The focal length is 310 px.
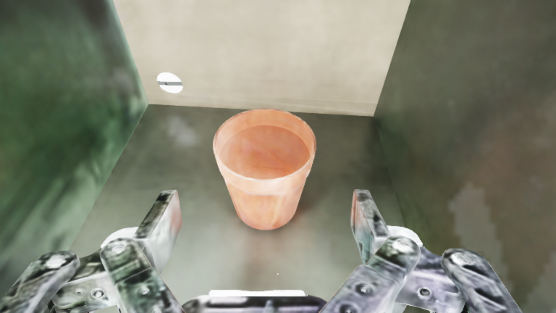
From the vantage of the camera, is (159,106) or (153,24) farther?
(159,106)

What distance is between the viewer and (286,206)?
0.24 meters

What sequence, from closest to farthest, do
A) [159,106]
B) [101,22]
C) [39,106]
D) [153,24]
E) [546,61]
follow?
[546,61]
[39,106]
[101,22]
[153,24]
[159,106]

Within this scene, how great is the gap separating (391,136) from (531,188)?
177 mm

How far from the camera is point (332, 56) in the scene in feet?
1.04

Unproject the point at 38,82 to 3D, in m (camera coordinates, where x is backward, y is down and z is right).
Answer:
(-0.209, -0.050, -0.165)

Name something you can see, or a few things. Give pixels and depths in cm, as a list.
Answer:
- terracotta-colored container (273, 138): 26.6 cm

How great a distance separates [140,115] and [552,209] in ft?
1.21

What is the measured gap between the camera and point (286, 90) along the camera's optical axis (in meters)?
0.35

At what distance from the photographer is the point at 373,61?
31.9 centimetres

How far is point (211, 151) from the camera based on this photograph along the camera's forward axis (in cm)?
32.9

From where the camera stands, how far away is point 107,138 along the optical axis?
295mm

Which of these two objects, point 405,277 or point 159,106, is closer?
point 405,277

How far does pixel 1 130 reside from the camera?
0.18 m

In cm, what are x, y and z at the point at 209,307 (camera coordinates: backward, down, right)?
(-8.8, 4.4, -2.0)

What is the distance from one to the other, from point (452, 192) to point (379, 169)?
119 millimetres

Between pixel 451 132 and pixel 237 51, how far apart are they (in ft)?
0.72

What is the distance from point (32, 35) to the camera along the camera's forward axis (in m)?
0.20
